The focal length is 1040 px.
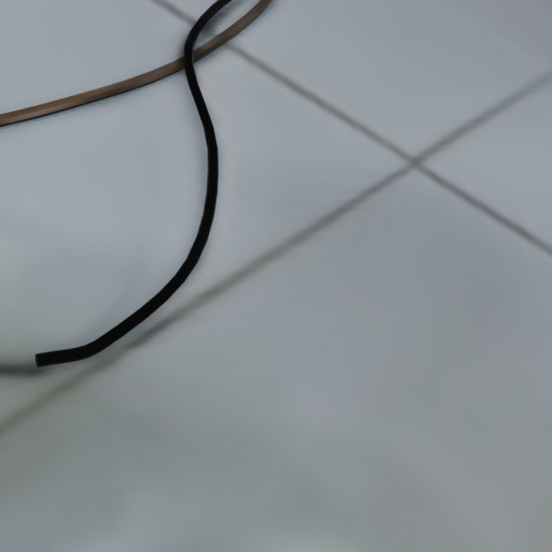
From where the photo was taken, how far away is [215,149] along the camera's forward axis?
1.917 feet

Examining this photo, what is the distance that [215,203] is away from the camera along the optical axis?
0.56 meters

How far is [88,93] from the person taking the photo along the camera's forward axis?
1.980 ft

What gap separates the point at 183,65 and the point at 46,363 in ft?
0.84

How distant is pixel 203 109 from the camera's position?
0.61m

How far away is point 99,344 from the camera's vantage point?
47.0cm

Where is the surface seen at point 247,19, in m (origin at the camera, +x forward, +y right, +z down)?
(0.693, -0.019, -0.173)

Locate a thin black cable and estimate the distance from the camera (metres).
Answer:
(211, 183), 0.563 metres

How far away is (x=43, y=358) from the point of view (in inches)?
18.01

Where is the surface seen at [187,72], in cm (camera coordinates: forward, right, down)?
(62.9, -5.5, -12.5)

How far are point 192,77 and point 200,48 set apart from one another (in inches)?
1.61

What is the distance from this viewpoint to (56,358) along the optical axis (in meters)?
0.46

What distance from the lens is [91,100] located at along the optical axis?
60.5cm
